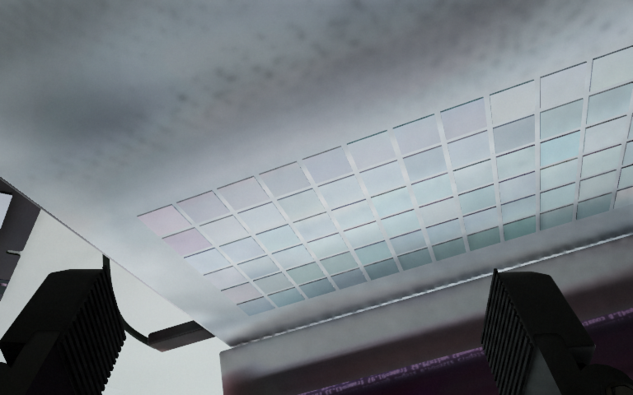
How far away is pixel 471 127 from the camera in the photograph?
202 mm

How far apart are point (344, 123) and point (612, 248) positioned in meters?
0.180

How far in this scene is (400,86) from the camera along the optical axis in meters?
0.182

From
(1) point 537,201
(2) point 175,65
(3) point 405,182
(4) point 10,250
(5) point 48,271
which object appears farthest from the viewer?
(5) point 48,271

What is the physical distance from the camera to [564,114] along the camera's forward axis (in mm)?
204

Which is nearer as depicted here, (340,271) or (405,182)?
(405,182)

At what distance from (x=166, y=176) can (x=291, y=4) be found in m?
0.085

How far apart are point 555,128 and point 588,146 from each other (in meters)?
0.023

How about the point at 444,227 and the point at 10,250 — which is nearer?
the point at 444,227

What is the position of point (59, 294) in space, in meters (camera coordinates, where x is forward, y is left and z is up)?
(0.081, 0.039, -0.015)

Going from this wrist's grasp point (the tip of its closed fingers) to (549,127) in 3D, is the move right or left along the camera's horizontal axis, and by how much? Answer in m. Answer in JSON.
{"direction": "right", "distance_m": 0.095}

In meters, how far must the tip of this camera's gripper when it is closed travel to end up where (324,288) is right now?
0.195

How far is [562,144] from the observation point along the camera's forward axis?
0.218m

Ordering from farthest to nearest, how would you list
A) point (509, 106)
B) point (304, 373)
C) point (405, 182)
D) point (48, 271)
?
point (48, 271)
point (304, 373)
point (405, 182)
point (509, 106)

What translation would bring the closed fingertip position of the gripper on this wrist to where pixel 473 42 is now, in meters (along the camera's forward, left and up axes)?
(0.077, -0.054, 0.069)

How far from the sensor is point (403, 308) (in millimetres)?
300

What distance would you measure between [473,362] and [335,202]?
4.86 inches

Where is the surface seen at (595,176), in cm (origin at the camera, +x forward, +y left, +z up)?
(24.0, -12.7, 1.0)

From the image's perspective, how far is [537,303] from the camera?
8.0cm

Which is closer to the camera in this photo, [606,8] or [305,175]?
[606,8]

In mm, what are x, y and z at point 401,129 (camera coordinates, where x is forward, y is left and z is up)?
(198, -32, 25)

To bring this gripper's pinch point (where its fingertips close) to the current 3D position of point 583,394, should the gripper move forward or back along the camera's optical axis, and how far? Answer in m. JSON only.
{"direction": "back", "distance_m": 0.029}

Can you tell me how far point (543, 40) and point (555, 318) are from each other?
12.7 cm

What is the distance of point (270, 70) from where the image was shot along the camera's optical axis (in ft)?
0.553

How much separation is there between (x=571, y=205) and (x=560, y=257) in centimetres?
4.3

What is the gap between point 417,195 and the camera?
232 mm

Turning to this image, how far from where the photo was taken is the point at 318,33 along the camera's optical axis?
0.526ft
